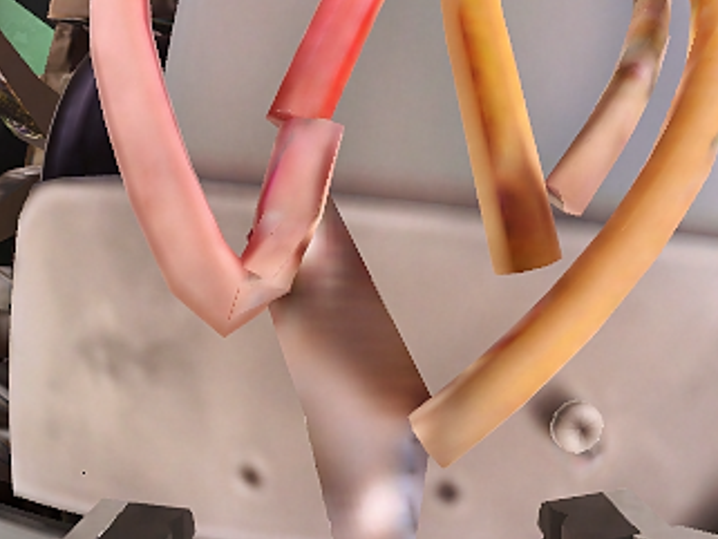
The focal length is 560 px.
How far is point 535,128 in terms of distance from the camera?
9.7 cm

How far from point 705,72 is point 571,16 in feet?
0.107

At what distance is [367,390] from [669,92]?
8.2cm

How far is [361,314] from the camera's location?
83 millimetres

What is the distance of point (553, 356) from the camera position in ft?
0.239

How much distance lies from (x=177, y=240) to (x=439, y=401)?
0.141 feet

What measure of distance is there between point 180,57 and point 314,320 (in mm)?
55

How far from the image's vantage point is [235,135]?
0.095 m

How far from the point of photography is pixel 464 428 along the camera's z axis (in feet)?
0.240

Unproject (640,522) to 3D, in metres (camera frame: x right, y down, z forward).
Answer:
(0.039, 0.037, 0.068)

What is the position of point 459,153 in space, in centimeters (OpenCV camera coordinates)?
(1.8, -2.0, 9.6)

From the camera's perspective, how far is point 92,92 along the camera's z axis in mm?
108

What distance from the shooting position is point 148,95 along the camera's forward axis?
0.075 metres

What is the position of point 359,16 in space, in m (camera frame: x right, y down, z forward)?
(0.000, -0.036, 0.075)

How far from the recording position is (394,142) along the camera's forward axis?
96mm

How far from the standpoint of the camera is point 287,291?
7.9 cm
